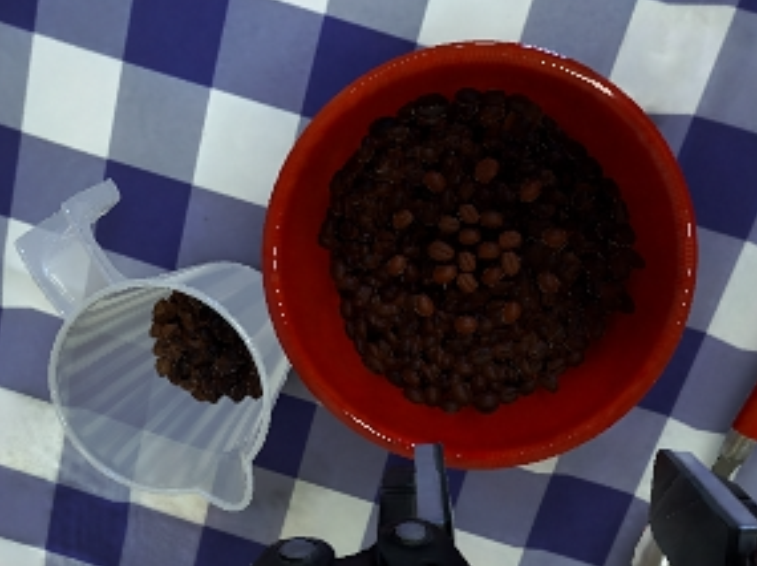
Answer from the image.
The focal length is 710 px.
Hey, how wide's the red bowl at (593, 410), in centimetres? 16.2
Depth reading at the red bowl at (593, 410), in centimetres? 28.2
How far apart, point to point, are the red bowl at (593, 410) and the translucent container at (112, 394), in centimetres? 19.7
